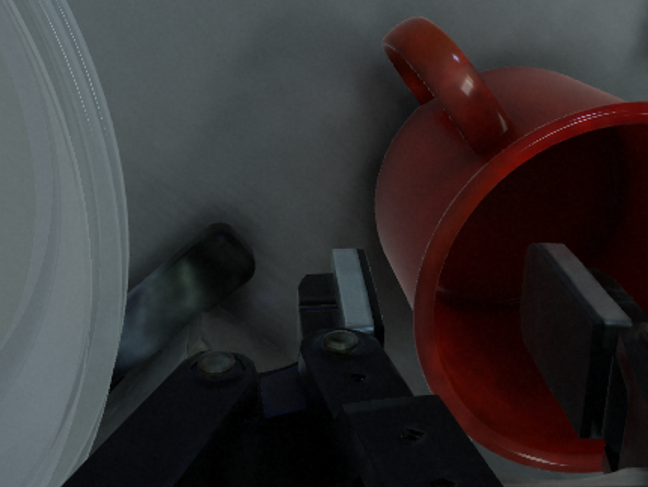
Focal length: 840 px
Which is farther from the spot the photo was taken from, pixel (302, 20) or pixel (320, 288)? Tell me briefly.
It's pixel (302, 20).

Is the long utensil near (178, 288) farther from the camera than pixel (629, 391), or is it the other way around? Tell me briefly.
The long utensil near (178, 288).

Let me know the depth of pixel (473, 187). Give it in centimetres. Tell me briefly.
Depth: 17.6 centimetres.

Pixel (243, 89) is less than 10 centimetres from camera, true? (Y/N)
N

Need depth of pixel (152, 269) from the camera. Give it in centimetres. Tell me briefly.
The camera is 26.0 centimetres from pixel (152, 269).

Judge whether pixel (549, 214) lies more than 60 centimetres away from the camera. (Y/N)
N

